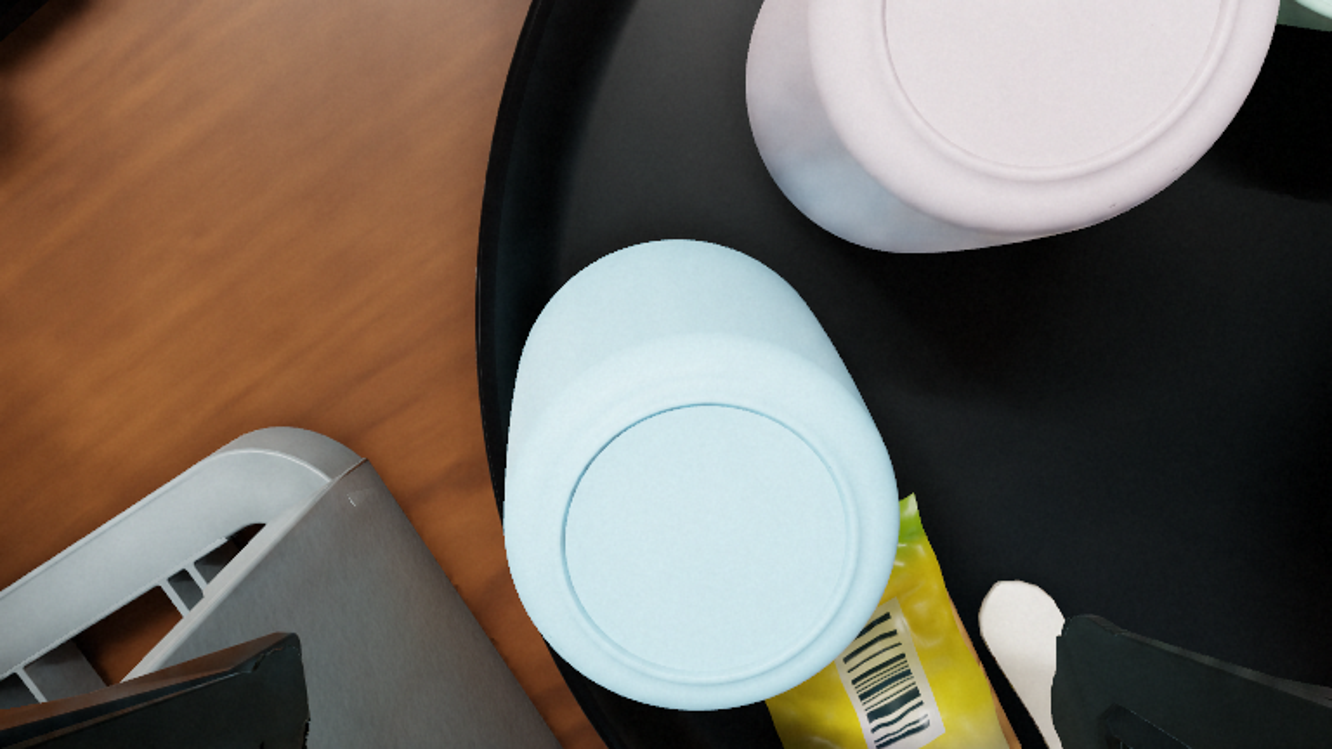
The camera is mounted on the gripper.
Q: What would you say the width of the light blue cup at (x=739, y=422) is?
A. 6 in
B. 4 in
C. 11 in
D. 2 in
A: D
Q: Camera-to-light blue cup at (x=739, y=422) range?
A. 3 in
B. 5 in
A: B
